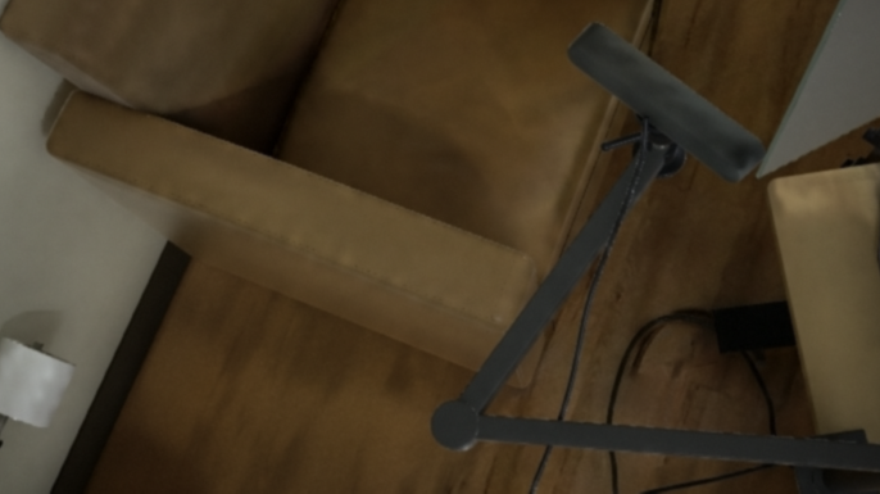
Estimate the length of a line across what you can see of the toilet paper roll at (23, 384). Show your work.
Real size ~ 10.3 cm
Edges: (8, 417), (39, 350)
Apparent size = sqrt((39 - 8)**2 + (417 - 350)**2) = 74 px
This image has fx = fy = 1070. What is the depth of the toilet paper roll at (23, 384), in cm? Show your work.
Distance from the camera = focal length * real size / apparent size = 1070 * 10.3 / 74 = 148.9 cm
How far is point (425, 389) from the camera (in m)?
2.047
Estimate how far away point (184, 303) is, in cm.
217.1
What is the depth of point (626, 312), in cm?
203.6
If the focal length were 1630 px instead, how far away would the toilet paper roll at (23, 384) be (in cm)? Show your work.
Distance from the camera = focal length * real size / apparent size = 1630 * 10.3 / 74 = 226.9 cm
